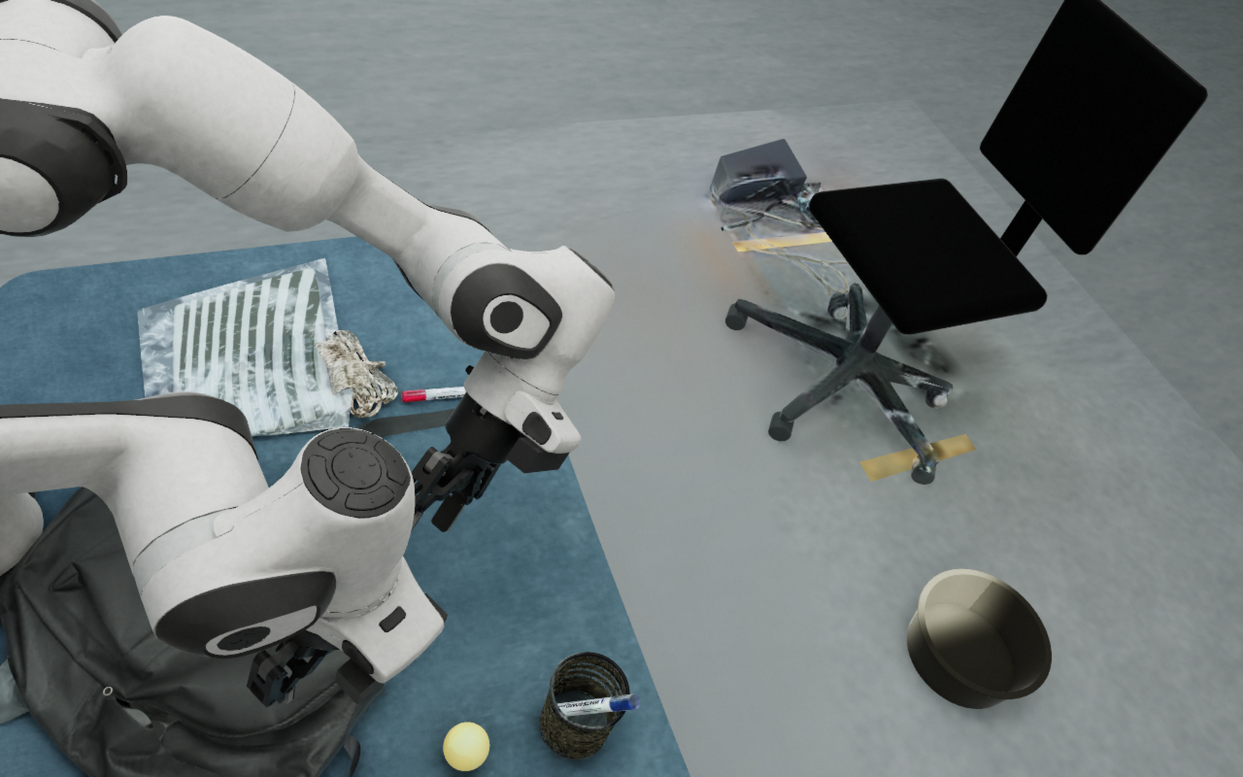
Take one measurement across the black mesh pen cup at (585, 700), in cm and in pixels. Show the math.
Physical span ≈ 12.7 cm
Edges: (569, 759), (599, 653)
Span in the image = √((599 − 569)² + (759 − 653)²) = 110 px
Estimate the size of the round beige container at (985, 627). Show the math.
Physical span ≈ 29.7 cm
Edges: (915, 611), (1047, 676)
Span in the image = √((1047 − 915)² + (676 − 611)²) = 147 px
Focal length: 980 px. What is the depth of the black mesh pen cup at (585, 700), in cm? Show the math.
Distance from the camera = focal length × physical span ÷ span in the image = 980 × 12.7 ÷ 110 = 113.1 cm
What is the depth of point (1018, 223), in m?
2.376
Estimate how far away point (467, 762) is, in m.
1.047
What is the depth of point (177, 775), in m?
0.986
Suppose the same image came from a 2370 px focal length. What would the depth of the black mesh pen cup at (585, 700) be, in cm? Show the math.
Distance from the camera = focal length × physical span ÷ span in the image = 2370 × 12.7 ÷ 110 = 273.6 cm
